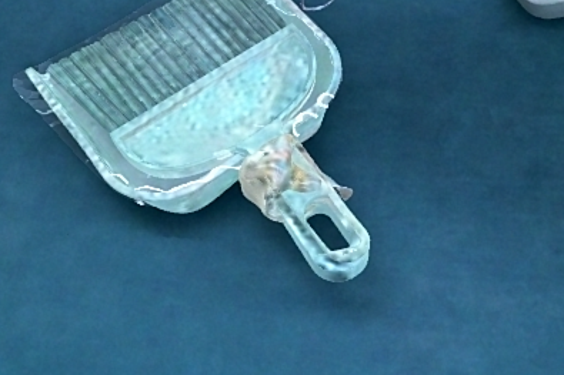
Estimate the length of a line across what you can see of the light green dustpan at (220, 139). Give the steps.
True size ≈ 12.9 cm
Edge pixels: (154, 206), (326, 34)
Apparent size = sqrt((326 - 154)^2 + (206 - 34)^2) = 243 px
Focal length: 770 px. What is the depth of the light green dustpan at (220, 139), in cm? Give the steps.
Depth = focal length * true size / apparent size = 770 * 12.9 / 243 = 40.9 cm
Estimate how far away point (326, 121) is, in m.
0.417
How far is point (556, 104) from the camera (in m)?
0.415
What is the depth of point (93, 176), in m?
0.409
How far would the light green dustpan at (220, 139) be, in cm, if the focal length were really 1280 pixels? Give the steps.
Depth = focal length * true size / apparent size = 1280 * 12.9 / 243 = 68.0 cm
